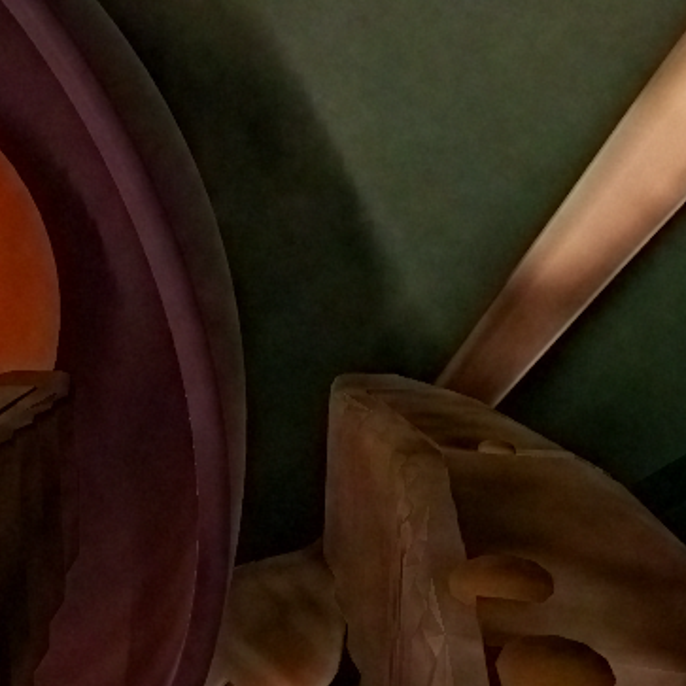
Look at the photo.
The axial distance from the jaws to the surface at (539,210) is 0.024 m.
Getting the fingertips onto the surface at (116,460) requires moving 0.013 m left, 0.023 m down and 0.034 m forward.
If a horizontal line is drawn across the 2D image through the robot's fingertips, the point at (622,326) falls above it.
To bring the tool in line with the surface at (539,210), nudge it right.
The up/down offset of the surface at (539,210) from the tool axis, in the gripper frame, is 0.019 m up.
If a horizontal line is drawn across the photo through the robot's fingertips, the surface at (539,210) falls above it.
